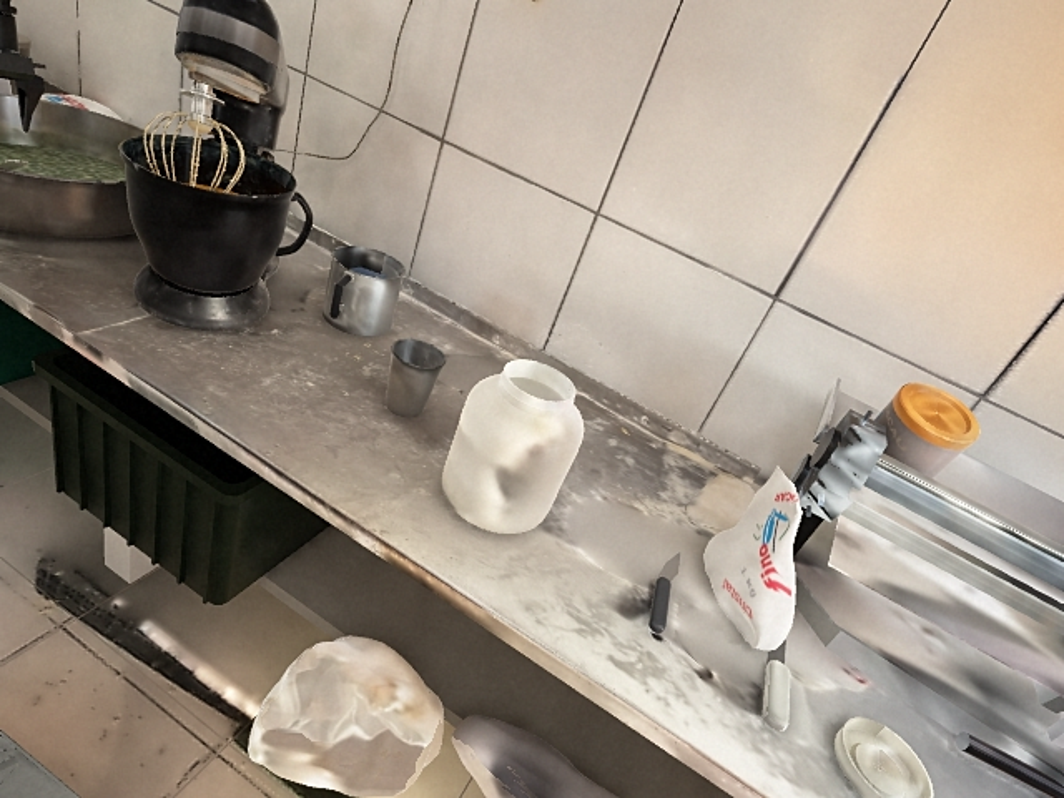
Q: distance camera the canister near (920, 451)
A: 79 cm
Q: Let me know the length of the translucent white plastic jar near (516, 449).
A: 22 cm
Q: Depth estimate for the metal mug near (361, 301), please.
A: 105 cm
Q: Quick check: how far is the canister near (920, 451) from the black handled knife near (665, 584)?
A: 36 cm
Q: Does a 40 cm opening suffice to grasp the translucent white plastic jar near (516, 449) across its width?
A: yes
